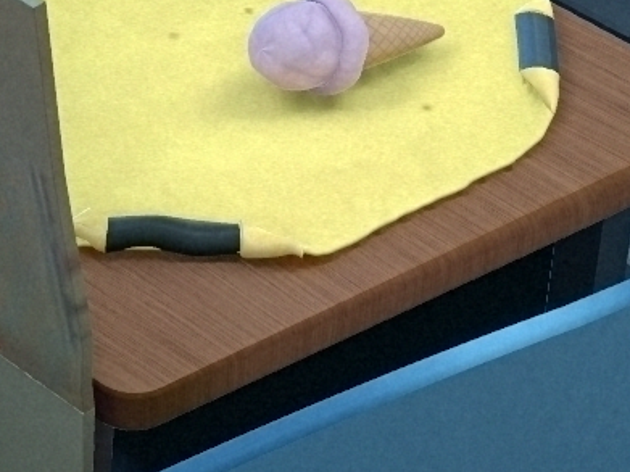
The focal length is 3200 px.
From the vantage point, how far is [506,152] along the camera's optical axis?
1.25 meters

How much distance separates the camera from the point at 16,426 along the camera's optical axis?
113.1 cm

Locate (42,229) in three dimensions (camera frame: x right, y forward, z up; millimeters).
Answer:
(-90, 1055, 2)

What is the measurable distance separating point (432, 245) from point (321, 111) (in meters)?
0.10

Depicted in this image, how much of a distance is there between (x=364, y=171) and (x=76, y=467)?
0.608 ft

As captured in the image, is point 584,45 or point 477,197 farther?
point 584,45

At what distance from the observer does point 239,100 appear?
126.4 cm

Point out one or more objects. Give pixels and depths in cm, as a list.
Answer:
- ice cream cone (305, 52): 124.0 cm

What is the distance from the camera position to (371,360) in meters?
1.99

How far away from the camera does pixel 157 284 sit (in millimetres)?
1156

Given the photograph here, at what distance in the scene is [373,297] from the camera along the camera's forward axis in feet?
3.81

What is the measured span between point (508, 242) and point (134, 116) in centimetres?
15.7

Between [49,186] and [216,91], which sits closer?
[49,186]

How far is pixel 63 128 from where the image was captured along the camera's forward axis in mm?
1237

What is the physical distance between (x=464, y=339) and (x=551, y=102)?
2.593 ft

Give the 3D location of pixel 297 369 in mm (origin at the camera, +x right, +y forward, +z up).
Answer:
(-11, 1935, -81)

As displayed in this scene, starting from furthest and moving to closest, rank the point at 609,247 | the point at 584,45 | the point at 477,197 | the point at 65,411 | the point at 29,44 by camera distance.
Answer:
the point at 609,247, the point at 584,45, the point at 477,197, the point at 65,411, the point at 29,44

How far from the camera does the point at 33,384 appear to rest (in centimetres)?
111.3
